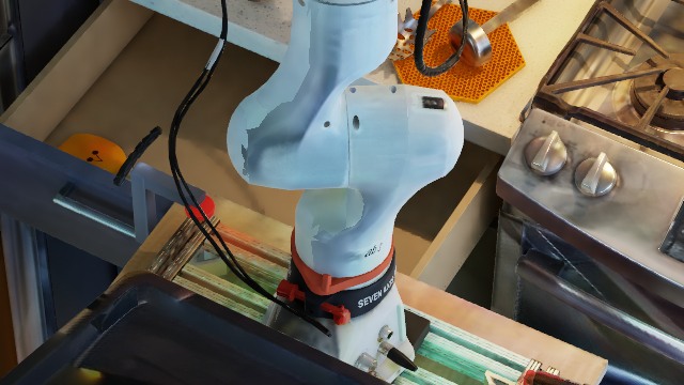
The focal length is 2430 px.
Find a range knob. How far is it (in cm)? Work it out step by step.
Position in the image: (594, 174)
Endpoints: (577, 186), (614, 167)
Apparent size = √((614 - 577)² + (186 - 167)²) = 42 px
Real size ≈ 5.2 cm
Depth = focal length × real size / apparent size = 2430 × 5.2 / 42 = 300.9 cm
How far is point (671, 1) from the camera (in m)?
3.349
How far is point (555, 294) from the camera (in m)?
3.164
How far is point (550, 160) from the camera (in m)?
3.081
